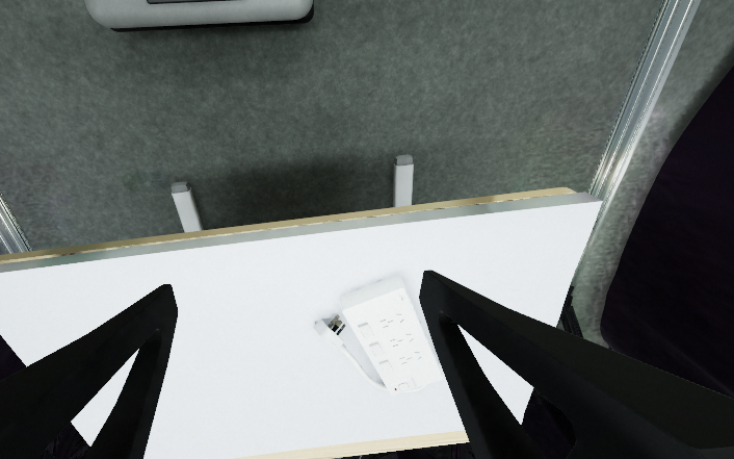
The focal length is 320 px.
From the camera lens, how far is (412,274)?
458 millimetres

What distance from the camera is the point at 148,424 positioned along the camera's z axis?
0.282 ft

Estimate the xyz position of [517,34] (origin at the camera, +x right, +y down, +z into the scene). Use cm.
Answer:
(39.3, -55.7, 94.1)

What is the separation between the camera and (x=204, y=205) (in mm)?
979

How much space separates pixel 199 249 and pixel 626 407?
0.389 m

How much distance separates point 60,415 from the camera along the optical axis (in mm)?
52

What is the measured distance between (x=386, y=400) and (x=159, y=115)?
91.1 cm

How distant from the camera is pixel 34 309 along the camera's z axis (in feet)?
1.144

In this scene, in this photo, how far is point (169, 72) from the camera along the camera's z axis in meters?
0.739

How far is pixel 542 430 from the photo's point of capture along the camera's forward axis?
5.509ft

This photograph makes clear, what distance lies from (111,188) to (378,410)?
3.228 ft

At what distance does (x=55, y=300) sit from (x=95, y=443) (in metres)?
0.437

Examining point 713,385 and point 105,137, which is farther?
point 713,385

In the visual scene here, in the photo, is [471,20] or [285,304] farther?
[471,20]

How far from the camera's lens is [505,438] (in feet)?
0.329

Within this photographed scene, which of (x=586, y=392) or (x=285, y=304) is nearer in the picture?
(x=586, y=392)

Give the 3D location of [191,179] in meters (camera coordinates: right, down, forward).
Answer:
(-0.586, -0.166, 0.919)

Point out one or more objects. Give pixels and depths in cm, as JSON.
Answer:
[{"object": "white power strip", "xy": [386, 334], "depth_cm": 47.5}, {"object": "white power cord", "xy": [323, 331], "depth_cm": 44.3}]
